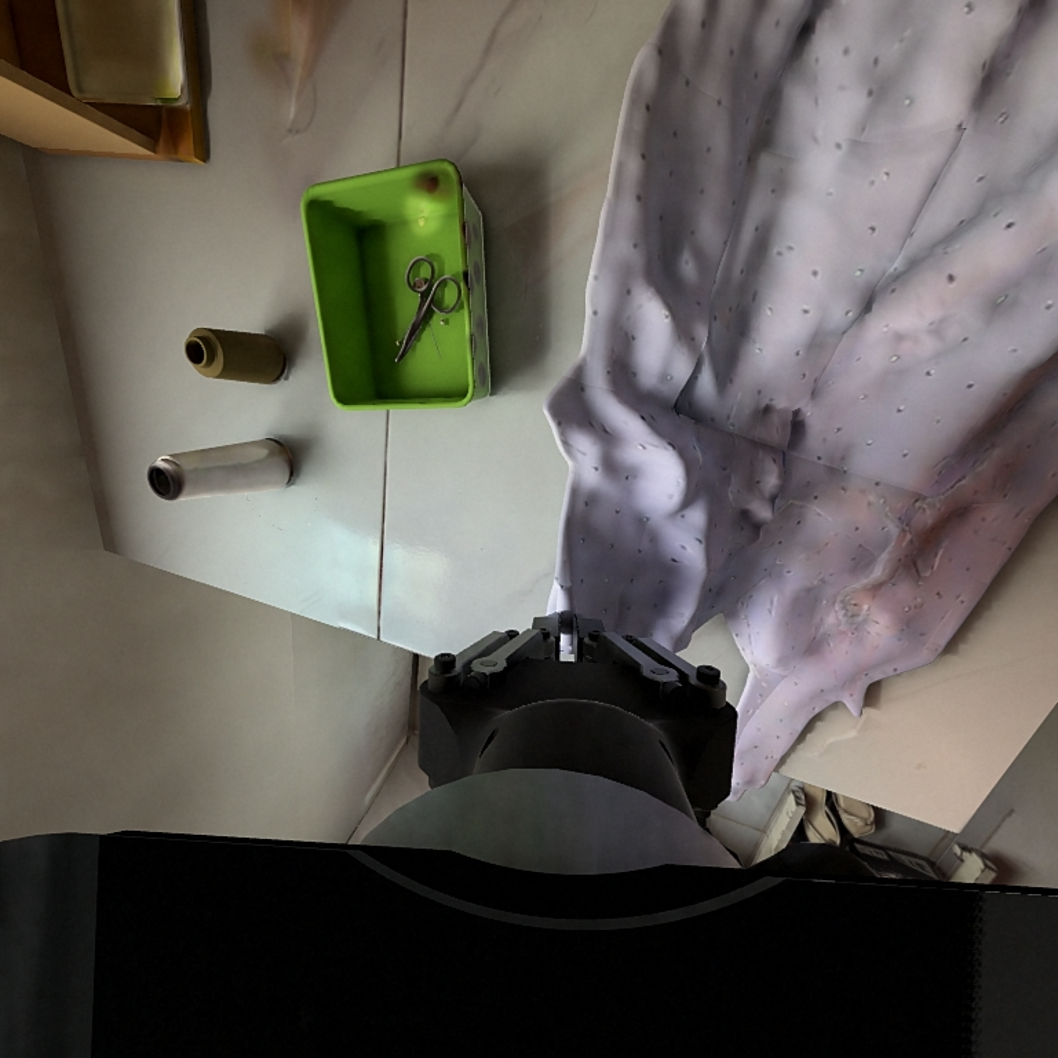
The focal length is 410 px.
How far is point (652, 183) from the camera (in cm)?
21.8
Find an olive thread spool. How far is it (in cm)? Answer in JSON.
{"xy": [229, 358], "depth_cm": 33.5}
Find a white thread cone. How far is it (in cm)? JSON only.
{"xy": [240, 463], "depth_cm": 36.7}
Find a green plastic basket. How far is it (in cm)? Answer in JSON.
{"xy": [390, 223], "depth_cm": 32.4}
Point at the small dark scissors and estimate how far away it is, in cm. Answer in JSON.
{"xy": [405, 346], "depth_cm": 34.3}
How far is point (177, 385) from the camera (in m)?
0.429
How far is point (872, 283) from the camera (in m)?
0.221
